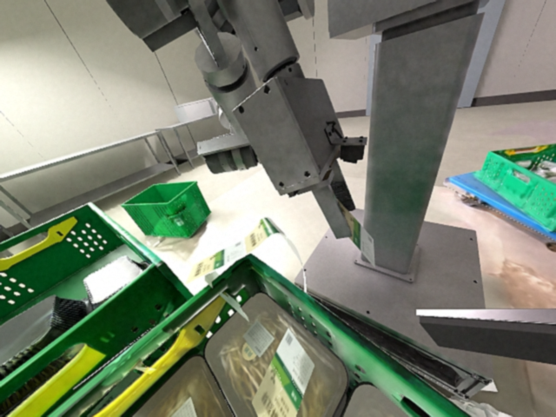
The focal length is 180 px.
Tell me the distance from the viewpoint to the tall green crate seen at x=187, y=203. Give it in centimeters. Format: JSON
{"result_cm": 176.3}
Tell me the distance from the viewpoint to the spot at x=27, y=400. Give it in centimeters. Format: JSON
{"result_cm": 23.6}
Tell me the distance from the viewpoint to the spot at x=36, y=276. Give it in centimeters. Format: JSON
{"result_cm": 60.7}
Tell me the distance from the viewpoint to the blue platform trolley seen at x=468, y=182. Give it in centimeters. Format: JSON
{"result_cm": 136.3}
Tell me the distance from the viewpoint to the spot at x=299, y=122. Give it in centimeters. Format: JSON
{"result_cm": 14.3}
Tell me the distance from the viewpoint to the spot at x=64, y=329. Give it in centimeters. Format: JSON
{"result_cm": 30.3}
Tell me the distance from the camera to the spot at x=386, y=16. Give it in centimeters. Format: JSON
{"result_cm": 32.3}
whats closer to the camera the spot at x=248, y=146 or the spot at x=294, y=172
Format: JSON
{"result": "spot at x=294, y=172"}
